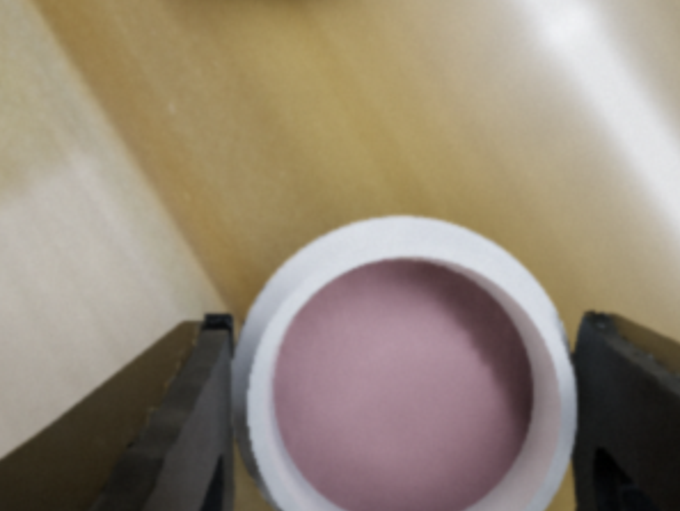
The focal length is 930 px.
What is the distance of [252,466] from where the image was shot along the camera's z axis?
9.2cm

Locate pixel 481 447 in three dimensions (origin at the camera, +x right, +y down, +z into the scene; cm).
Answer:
(1.4, 1.8, 9.3)

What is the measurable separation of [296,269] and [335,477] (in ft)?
0.067

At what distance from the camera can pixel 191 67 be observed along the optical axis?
13.6cm

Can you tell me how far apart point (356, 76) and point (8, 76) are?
5.2 centimetres

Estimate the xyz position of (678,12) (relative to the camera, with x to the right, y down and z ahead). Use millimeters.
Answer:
(51, -36, 137)

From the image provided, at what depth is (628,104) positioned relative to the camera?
13.8 centimetres

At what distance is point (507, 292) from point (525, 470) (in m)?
0.018

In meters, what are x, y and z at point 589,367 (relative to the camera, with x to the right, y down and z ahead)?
(0.023, 0.010, 0.088)

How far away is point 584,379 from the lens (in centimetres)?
8.9

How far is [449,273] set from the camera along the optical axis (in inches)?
3.65

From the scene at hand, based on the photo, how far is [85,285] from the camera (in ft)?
0.451

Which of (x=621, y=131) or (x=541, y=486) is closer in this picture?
(x=541, y=486)

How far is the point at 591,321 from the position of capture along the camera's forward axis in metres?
0.088

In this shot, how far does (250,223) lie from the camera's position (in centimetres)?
13.7

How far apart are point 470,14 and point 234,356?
0.070 m

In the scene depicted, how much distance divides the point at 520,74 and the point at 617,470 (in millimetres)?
69

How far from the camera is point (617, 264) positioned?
139 mm

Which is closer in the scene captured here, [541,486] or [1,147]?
[541,486]

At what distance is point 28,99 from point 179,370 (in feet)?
0.247
